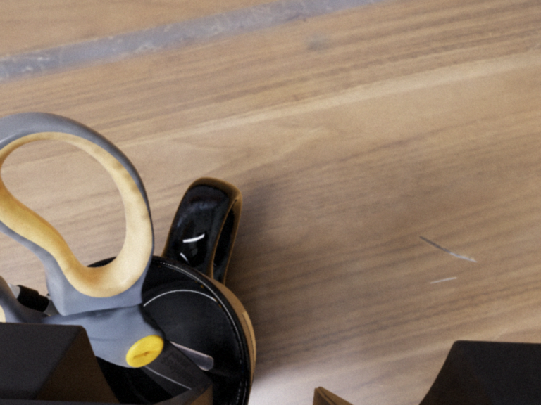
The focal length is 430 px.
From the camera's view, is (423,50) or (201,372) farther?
(423,50)

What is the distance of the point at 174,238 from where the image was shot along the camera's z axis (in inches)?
7.28

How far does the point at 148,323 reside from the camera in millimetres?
172

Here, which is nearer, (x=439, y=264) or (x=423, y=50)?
(x=439, y=264)

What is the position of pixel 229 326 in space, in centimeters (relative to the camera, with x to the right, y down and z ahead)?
(-2.5, 7.6, 26.4)

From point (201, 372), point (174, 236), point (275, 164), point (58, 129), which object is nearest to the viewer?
point (58, 129)

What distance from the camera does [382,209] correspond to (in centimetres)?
29.0

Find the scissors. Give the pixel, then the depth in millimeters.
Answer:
(123, 333), 166 millimeters

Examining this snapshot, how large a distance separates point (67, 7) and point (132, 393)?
0.276 meters

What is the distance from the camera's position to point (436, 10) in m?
0.326

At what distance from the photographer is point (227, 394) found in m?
0.254

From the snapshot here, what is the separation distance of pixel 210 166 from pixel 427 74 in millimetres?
171

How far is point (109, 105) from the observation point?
304 millimetres

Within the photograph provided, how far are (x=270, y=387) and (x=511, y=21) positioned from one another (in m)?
0.315

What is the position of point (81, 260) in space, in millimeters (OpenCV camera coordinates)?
(-122, 38, 279)

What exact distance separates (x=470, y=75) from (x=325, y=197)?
0.143 meters

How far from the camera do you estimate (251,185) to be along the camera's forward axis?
29.2cm

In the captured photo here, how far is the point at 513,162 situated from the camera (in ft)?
0.980
